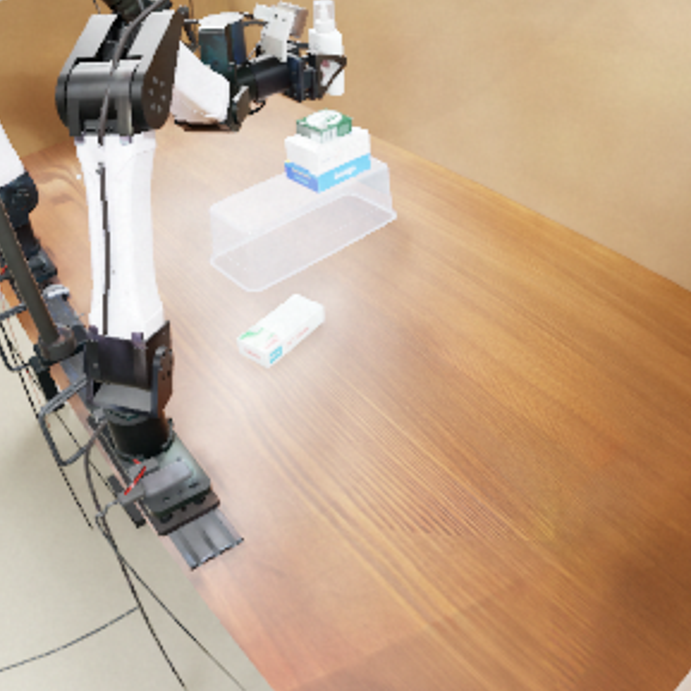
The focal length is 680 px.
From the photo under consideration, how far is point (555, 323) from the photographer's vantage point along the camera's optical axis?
915mm

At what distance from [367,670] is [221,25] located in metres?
0.732

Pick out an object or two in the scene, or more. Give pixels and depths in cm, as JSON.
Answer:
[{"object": "clear plastic container", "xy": [268, 249], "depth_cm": 97.3}, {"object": "white box", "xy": [283, 323], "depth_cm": 89.3}]

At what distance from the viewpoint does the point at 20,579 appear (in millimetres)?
1398

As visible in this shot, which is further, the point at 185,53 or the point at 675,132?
the point at 675,132

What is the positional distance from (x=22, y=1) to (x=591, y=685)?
1.553 m

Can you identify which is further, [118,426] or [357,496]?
[357,496]

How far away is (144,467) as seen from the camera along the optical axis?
66.6 cm

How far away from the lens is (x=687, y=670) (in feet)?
1.768

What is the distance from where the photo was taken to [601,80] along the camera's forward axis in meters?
0.889

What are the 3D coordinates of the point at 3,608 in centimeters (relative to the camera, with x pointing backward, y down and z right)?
(-133.6, 63.0, -74.1)

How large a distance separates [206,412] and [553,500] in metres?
0.416

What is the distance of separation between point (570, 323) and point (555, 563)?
14.81 inches

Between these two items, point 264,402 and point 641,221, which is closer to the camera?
point 264,402

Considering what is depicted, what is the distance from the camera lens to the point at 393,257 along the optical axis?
1.051 metres

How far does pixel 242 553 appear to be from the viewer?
0.665 m

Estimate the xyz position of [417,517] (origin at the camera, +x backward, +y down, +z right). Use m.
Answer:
(-0.695, 0.180, 0.077)

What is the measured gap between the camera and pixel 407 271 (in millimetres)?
1021
